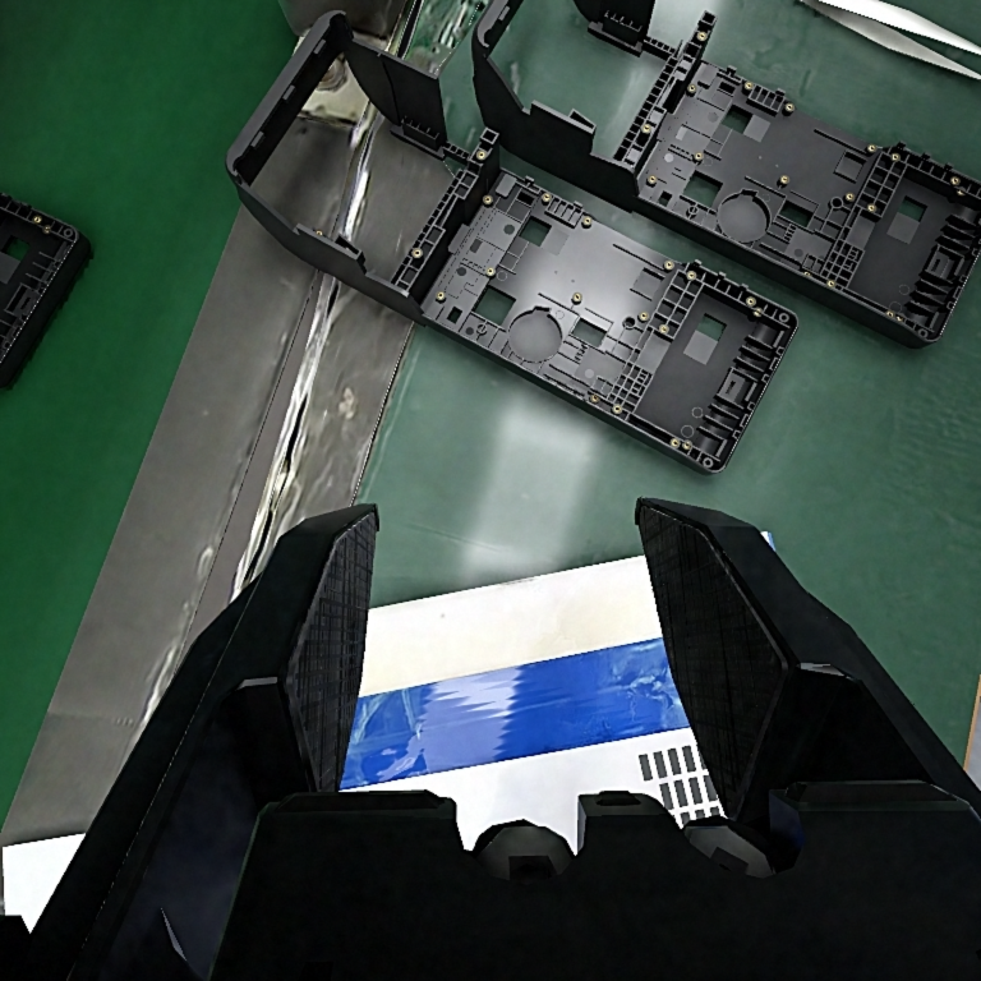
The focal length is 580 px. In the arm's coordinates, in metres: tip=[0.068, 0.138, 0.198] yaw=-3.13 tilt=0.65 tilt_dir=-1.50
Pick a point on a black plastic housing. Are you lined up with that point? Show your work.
Black plastic housing: pixel (695, 388)
Going straight down, the gripper lands at: (505, 534)
Offset right in the picture ≈ 0.079 m
Offset up in the picture ≈ 0.058 m
Picture right, in the arm's axes = (cos(yaw), sin(yaw)) = (cos(-3.13), sin(-3.13)) = (-1.000, -0.012)
Picture up, in the arm's axes = (-sin(yaw), cos(yaw)) = (0.012, -1.000)
Move = offset right * picture right + offset up * picture up = 0.079 * (-1.000, -0.012) + 0.058 * (0.012, -1.000) = (-0.078, -0.059) m
Goal = tip + move = (0.068, 0.138) + (-0.078, -0.059) = (-0.010, 0.079) m
Distance to move = sqrt((-0.078)^2 + (-0.059)^2) = 0.098 m
Lined up (within 0.02 m)? 0.098 >= 0.02, so no
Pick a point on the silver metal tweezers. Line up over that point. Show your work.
Silver metal tweezers: pixel (866, 22)
Going straight down, the gripper lands at: (505, 534)
Offset right in the picture ≈ 0.166 m
Offset up in the picture ≈ 0.228 m
Picture right, in the arm's axes = (cos(yaw), sin(yaw)) = (cos(-3.13), sin(-3.13)) = (-1.000, -0.012)
Picture up, in the arm's axes = (-sin(yaw), cos(yaw)) = (0.012, -1.000)
Move = offset right * picture right + offset up * picture up = 0.166 * (-1.000, -0.012) + 0.228 * (0.012, -1.000) = (-0.163, -0.230) m
Goal = tip + move = (0.068, 0.138) + (-0.163, -0.230) = (-0.095, -0.092) m
Distance to move = sqrt((-0.163)^2 + (-0.230)^2) = 0.282 m
Already lined up (within 0.02 m)? 0.282 >= 0.02, so no
